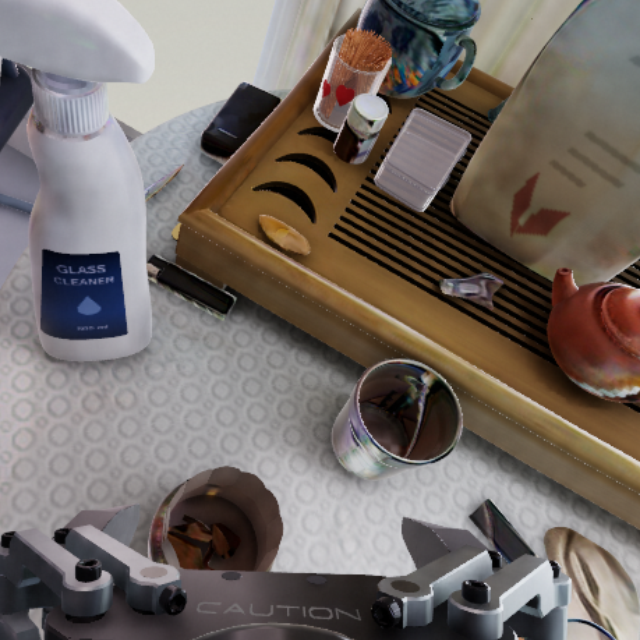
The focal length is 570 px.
distance camera the white spray bottle at (81, 183)
[centimetres] Answer in JSON.

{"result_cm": 24.5}

If you stretched a string from the cup at (399, 396) straight to the spot at pixel (618, 453), how long would it be, in centimetres? Answer in JSON.

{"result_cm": 14.2}

How much is the distance from the white spray bottle at (81, 183) to the spot at pixel (545, 170), in centimetres? Answer in JSON.

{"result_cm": 30.7}

Which of the cup at (399, 396) or the spot at pixel (335, 623) is the shorter distance from the camera? Answer in JSON.

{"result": "spot at pixel (335, 623)"}

closer to camera: the tea pouch at (616, 113) or the spot at pixel (116, 7)? Answer in JSON.

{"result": "spot at pixel (116, 7)"}

Depth-wise, which is further back, the spot at pixel (545, 170) or the spot at pixel (55, 74)? Answer in JSON.

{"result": "spot at pixel (545, 170)"}

Q: distance between the spot at pixel (207, 267) and the spot at pixel (116, 7), in centimetres? Answer in JSON.

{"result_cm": 24.9}

